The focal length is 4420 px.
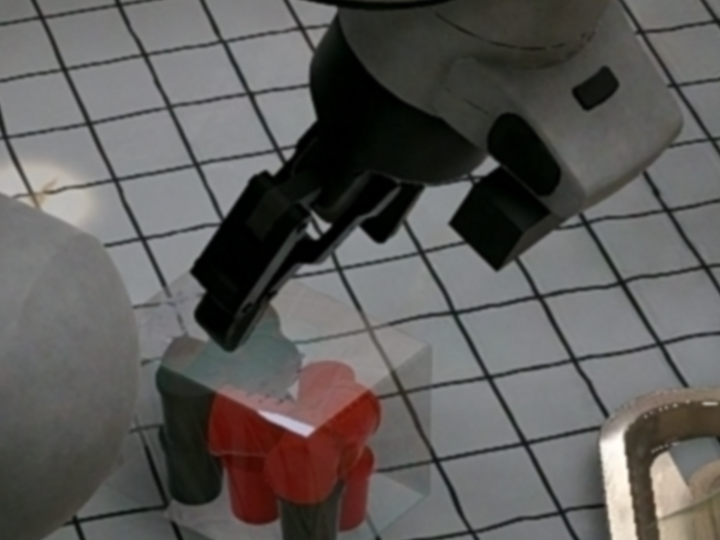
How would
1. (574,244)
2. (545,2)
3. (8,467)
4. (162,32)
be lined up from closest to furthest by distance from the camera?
(8,467), (545,2), (574,244), (162,32)

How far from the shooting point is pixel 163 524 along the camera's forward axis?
1770mm

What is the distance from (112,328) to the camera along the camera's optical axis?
1.25 meters

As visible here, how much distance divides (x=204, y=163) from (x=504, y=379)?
0.681 ft

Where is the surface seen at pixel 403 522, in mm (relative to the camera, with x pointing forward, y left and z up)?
(1773, -18, -102)

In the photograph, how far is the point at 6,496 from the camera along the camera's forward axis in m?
1.24

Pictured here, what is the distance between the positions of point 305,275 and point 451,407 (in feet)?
0.37

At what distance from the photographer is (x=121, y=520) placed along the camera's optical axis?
177.0 centimetres

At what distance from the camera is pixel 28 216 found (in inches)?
49.42

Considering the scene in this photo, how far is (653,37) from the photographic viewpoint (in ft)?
6.79

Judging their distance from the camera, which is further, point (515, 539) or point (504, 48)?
point (515, 539)

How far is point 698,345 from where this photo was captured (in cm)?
186.6

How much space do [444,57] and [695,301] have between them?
38.1cm

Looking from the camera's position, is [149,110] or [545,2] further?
[149,110]

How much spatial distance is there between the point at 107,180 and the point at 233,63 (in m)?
0.11

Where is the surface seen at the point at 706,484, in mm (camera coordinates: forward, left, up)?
(1777, -139, -86)

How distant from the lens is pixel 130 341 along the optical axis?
126.2 cm

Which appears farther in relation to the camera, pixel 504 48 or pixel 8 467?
pixel 504 48

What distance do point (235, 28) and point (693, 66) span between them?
0.706 ft

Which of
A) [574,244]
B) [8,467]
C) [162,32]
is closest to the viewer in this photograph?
[8,467]

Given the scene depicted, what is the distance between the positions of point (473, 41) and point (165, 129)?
491mm

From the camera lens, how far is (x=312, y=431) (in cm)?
169.5

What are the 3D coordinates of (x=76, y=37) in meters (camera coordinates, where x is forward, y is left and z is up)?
(2.070, 0.133, 0.109)
